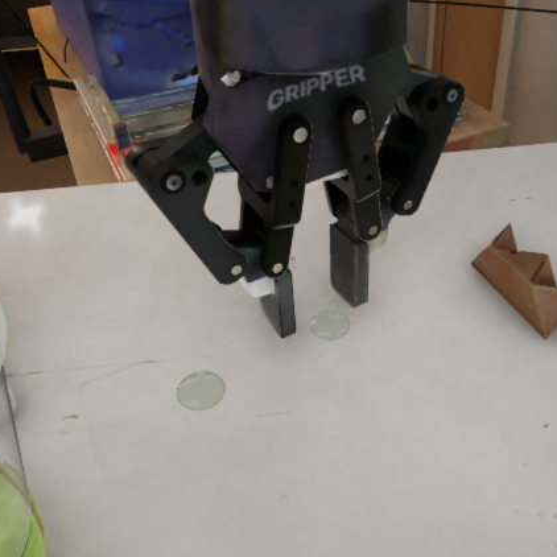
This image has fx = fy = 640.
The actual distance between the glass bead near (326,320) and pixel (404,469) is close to 0.082 m.
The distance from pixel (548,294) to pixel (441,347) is 0.053 m.
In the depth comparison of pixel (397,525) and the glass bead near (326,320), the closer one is pixel (397,525).
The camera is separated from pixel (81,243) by 0.382 m.
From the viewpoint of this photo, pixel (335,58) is 0.191 m away.
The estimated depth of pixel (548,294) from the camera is 0.282 m.
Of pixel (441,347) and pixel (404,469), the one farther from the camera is pixel (441,347).
